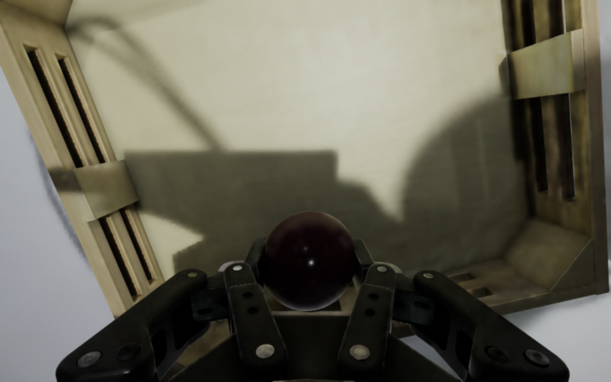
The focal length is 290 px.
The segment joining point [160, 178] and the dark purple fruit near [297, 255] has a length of 12.9cm.
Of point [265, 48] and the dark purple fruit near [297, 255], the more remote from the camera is point [265, 48].
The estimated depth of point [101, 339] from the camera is 8.8cm.
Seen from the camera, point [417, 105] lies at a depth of 20.3cm.
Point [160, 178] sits 21.2cm from the camera.
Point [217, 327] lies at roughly 23.3cm from the camera.
